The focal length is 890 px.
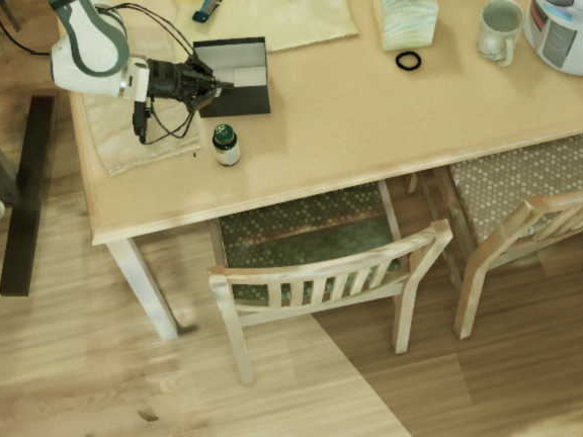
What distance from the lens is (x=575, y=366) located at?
2.443 meters

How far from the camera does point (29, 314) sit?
2.547 m

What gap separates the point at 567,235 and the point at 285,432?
91.3 centimetres

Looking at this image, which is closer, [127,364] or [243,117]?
[243,117]

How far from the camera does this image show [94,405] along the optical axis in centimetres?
243.2

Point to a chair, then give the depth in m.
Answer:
[363,244], 2.129 m

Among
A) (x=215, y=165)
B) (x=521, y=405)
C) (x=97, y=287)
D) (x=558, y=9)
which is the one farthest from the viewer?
(x=97, y=287)

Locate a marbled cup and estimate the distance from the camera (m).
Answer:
(502,40), 1.873 m

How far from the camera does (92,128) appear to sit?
1.891 m

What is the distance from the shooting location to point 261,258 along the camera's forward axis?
2121mm

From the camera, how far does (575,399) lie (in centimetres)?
240.6

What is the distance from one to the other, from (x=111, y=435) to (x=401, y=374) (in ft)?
2.646

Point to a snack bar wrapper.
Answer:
(206, 11)

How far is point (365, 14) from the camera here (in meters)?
2.008

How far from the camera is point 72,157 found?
9.049 feet

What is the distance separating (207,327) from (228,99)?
0.892 m

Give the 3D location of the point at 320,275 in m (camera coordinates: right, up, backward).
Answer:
(0.054, -0.107, -1.661)

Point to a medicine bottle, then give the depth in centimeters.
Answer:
(230, 154), 180.7 centimeters

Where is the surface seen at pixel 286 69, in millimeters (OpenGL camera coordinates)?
(-10, 329, -1952)

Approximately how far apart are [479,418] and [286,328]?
57.8 centimetres

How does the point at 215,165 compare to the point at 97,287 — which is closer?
the point at 215,165
